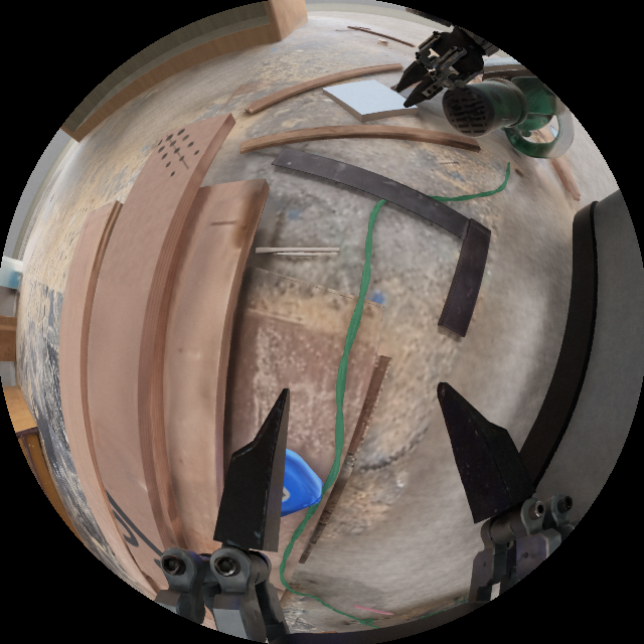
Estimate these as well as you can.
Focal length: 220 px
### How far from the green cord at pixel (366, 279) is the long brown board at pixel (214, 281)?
Around 0.133 m.

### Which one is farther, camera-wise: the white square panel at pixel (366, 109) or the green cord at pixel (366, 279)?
It's the white square panel.

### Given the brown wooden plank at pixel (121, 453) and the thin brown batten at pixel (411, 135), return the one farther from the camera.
Looks like the thin brown batten.

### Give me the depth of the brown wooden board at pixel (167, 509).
I'd say 0.151 m.

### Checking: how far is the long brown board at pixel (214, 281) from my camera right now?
0.175 m.

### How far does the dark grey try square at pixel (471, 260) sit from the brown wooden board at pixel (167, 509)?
Estimated: 0.464 m.

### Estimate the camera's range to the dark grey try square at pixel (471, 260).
Its depth is about 0.216 m.

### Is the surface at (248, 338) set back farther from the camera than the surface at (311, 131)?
No

